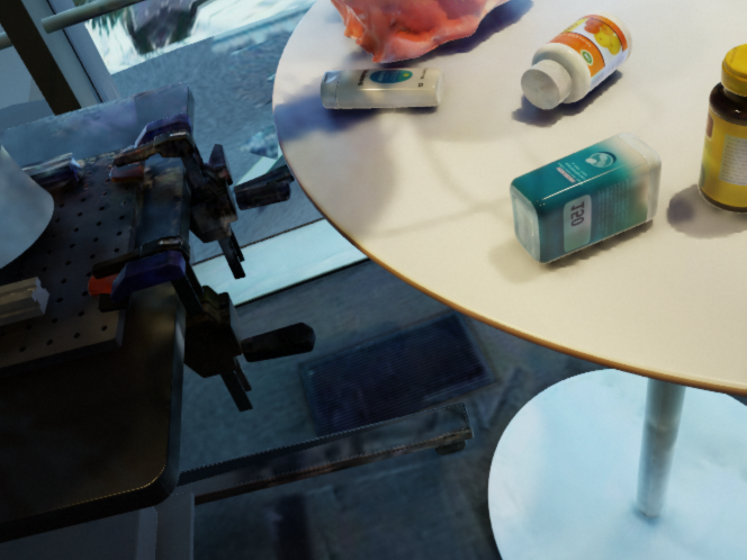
Need the white shampoo bottle located at (412, 89)'s length. In metres, please.
0.102 meters
Need depth of the white shampoo bottle located at (412, 89) from the camera. In metres, please.
0.646 meters
